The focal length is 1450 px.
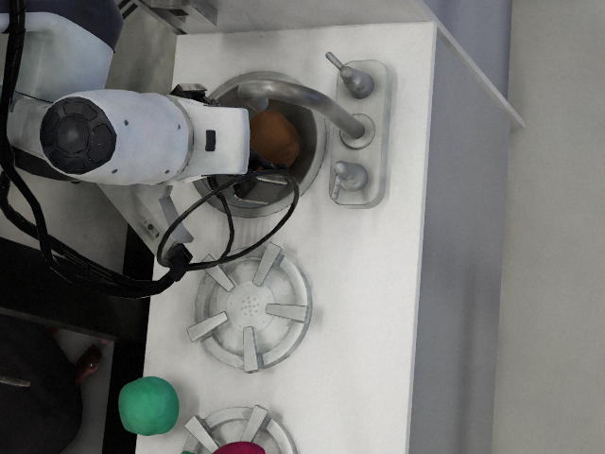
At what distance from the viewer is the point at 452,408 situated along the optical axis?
1.638 m

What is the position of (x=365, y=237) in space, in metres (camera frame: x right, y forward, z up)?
(0.065, 1.510, -0.011)

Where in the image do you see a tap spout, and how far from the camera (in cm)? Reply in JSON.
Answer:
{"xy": [263, 90], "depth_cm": 140.2}

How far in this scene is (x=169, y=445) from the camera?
154.3 cm

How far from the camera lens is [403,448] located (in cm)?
145.0

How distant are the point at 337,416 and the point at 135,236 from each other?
68.2 centimetres

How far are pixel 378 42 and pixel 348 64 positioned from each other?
4.3 centimetres

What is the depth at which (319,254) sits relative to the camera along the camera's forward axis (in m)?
1.525

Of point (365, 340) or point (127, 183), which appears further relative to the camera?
point (365, 340)

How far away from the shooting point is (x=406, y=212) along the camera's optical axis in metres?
1.500

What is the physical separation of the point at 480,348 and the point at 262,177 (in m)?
0.425

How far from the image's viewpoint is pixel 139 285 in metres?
1.433

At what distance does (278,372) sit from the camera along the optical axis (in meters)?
1.515

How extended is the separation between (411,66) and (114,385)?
0.750 metres

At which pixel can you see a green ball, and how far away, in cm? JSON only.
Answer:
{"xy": [142, 400], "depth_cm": 149.6}

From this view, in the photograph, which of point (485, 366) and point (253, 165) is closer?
point (253, 165)

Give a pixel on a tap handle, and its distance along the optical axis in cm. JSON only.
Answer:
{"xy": [356, 82], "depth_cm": 149.7}

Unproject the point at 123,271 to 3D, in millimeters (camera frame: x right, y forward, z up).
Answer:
(-256, 2076, -64)

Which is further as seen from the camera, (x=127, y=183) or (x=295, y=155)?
(x=295, y=155)

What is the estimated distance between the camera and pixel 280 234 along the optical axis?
1546 mm
